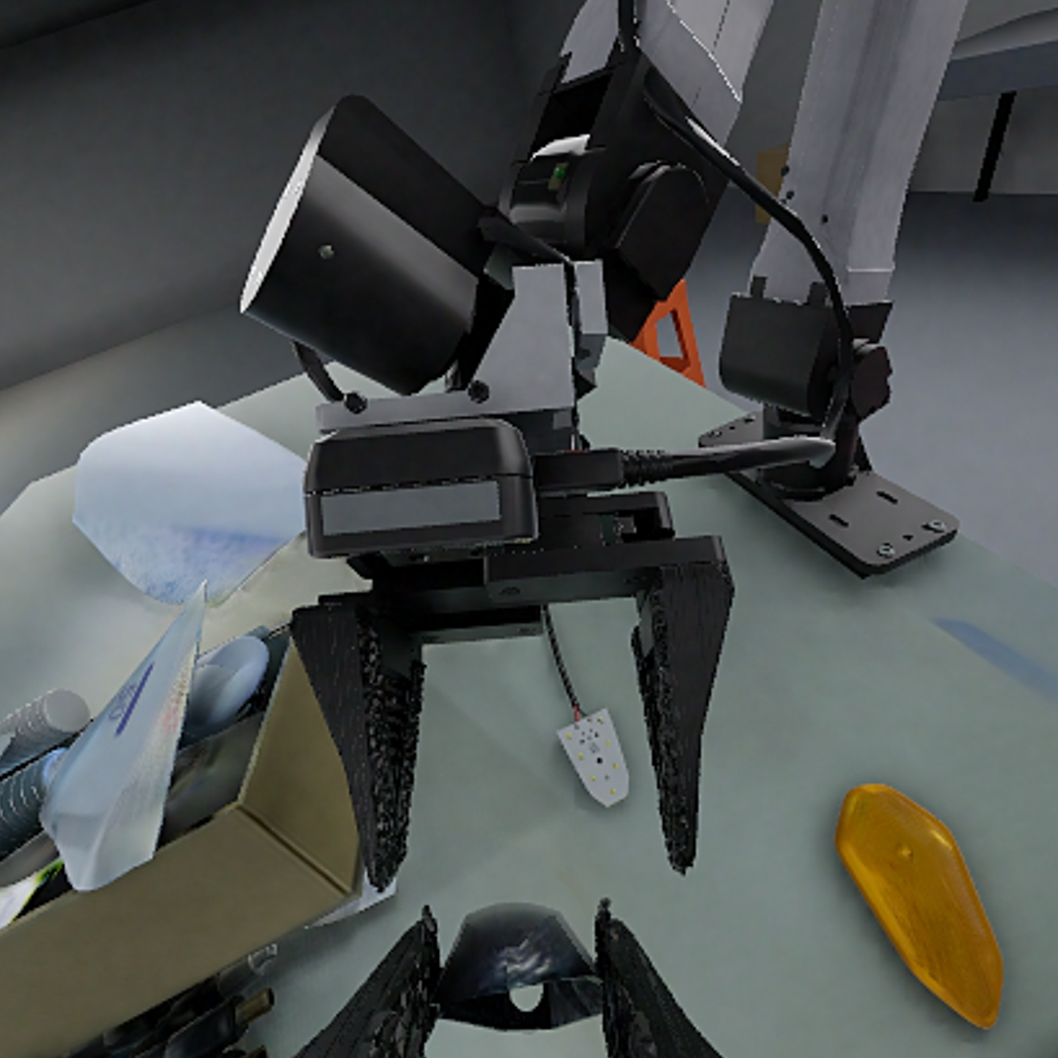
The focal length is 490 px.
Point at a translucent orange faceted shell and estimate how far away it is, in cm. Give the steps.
Location: (917, 896)
Edges: (884, 930), (971, 877)
Apparent size = √((971 - 884)² + (930 - 877)²) = 102 px
Physical size ≈ 4.2 cm
Distance = focal length · physical size / apparent size = 490 · 4.2 / 102 = 20.2 cm
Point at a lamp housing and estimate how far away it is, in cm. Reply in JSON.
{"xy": [518, 945], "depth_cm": 8.6}
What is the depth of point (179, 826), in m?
0.225
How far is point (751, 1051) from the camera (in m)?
0.187
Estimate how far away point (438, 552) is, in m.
0.151
